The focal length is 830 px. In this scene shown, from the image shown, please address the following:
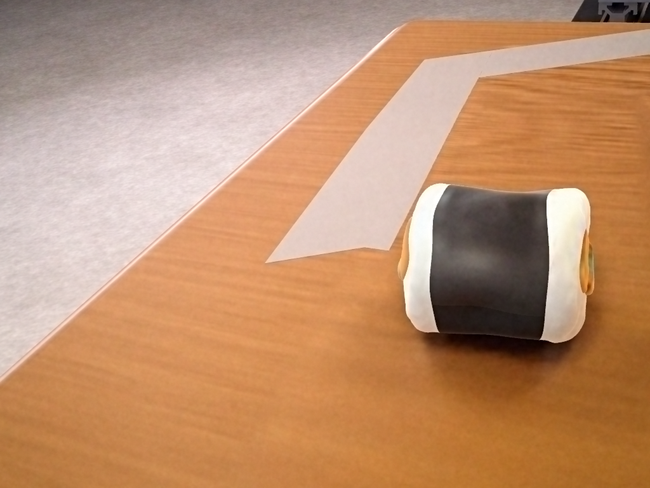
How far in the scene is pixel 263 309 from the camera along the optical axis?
0.201 m

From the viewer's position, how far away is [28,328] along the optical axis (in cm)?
143.5

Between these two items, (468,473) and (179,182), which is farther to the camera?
(179,182)

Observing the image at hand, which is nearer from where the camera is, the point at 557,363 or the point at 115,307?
the point at 557,363

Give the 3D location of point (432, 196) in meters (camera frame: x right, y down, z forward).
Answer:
(0.023, -0.010, 0.179)

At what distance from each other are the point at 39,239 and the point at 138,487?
1.651 meters

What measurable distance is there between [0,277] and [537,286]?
1583 millimetres

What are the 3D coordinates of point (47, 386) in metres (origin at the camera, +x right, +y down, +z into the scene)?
(-0.062, 0.032, 0.186)

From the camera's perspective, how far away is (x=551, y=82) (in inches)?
11.90

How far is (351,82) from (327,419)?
19.0 centimetres

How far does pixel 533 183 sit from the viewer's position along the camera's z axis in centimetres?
23.9

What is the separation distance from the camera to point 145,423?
171 mm

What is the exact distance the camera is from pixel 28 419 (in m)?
0.177

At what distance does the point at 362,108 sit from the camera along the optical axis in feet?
0.992

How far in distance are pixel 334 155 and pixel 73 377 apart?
0.119m

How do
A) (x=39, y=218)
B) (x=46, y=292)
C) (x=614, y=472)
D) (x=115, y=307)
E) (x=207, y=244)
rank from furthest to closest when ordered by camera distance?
1. (x=39, y=218)
2. (x=46, y=292)
3. (x=207, y=244)
4. (x=115, y=307)
5. (x=614, y=472)

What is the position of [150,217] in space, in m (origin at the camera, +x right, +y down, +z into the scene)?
(-0.363, -0.055, 1.735)

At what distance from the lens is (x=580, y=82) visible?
0.299m

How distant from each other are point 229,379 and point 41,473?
4.2 cm

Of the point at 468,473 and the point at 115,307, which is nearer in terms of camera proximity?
the point at 468,473

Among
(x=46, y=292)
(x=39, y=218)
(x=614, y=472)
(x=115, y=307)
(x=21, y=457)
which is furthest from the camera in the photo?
(x=39, y=218)

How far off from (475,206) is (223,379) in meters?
0.065

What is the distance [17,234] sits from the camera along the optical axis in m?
1.743
